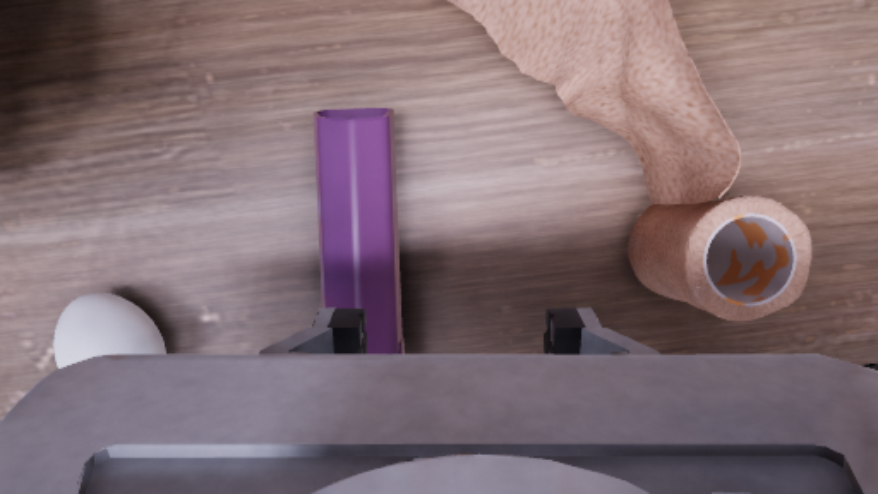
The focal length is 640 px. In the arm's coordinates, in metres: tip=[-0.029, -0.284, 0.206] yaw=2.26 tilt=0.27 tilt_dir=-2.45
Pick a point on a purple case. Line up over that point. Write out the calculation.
Purple case: pixel (364, 258)
Where the gripper would land: (450, 284)
Error right in the picture: about -0.039 m
Error up in the picture: about 0.017 m
Picture right, in the arm's axes = (cos(yaw), sin(yaw)) = (cos(2.26), sin(2.26)) = (-0.636, 0.772)
Picture up, in the arm's axes = (-sin(yaw), cos(yaw)) = (-0.772, -0.636)
Move = error right * picture right + error up * picture up = -0.039 * (-0.636, 0.772) + 0.017 * (-0.772, -0.636) = (0.012, -0.041) m
Goal = tip + move = (-0.029, -0.284) + (0.012, -0.041) = (-0.017, -0.325) m
Length of the move = sqrt(0.012^2 + (-0.041)^2) = 0.043 m
Lined up before the move (within 0.02 m)? 0.043 >= 0.02, so no
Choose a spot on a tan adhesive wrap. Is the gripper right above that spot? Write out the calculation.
Tan adhesive wrap: pixel (673, 119)
Where the gripper would land: (450, 284)
Error right in the picture: about 0.091 m
Error up in the picture: about 0.076 m
Picture right, in the arm's axes = (cos(yaw), sin(yaw)) = (cos(2.26), sin(2.26)) = (-0.636, 0.772)
Picture up, in the arm's axes = (-sin(yaw), cos(yaw)) = (-0.772, -0.636)
Move = error right * picture right + error up * picture up = 0.091 * (-0.636, 0.772) + 0.076 * (-0.772, -0.636) = (-0.117, 0.022) m
Goal = tip + move = (-0.029, -0.284) + (-0.117, 0.022) = (-0.146, -0.262) m
Length of the move = sqrt((-0.117)^2 + 0.022^2) = 0.119 m
Lined up (within 0.02 m)? 0.119 >= 0.02, so no
